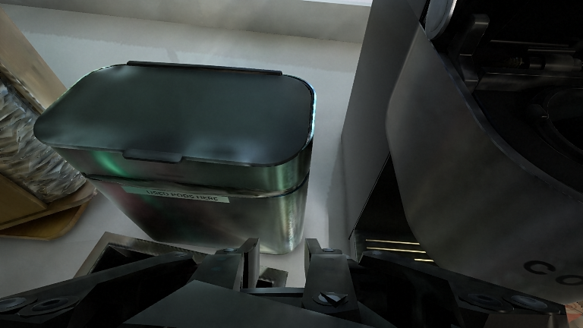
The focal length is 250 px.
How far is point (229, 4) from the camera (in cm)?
75.6
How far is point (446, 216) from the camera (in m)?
0.14
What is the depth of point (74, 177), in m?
0.39
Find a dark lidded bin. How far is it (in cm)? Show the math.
Location: (155, 130)
Opposite edges: (35, 137), (310, 166)
Size in the image = √((310 − 35)² + (166 − 137)²) = 277 px
Real size ≈ 22.4 cm
Depth = focal length × real size ÷ size in the image = 250 × 22.4 ÷ 277 = 20.2 cm
